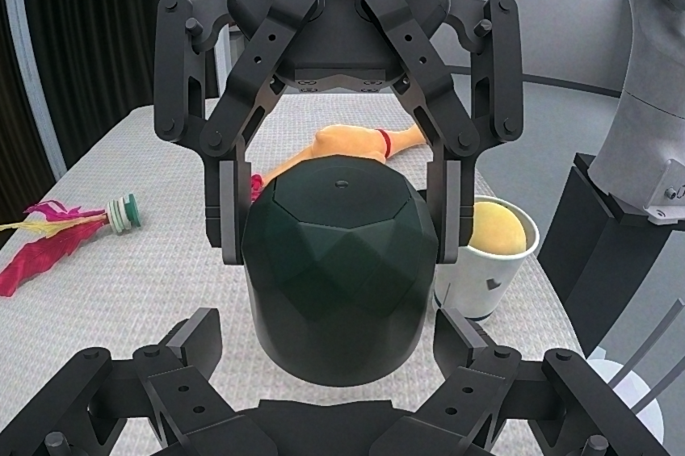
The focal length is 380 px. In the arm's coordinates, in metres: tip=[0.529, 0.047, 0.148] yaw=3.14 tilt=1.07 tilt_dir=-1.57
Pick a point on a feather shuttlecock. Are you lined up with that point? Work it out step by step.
Feather shuttlecock: at (38, 254)
Spot straight below the gripper: (329, 430)
Offset right in the picture: about -0.314 m
Offset up in the picture: about 0.140 m
Picture right, in the arm's axes = (cos(yaw), sin(yaw)) = (cos(3.14), sin(3.14)) = (-1.000, 0.002)
Picture up, in the arm's axes = (-sin(yaw), cos(yaw)) = (-0.002, -1.000)
Move = offset right * picture right + offset up * picture up = -0.314 * (-1.000, 0.002) + 0.140 * (-0.002, -1.000) = (0.314, -0.141) m
New position = tip + move = (0.529, 0.047) + (0.314, -0.141) = (0.843, -0.094) m
Distance to move = sqrt(0.314^2 + (-0.141)^2) = 0.344 m
Lined up (within 0.02 m)? 0.344 >= 0.02, so no
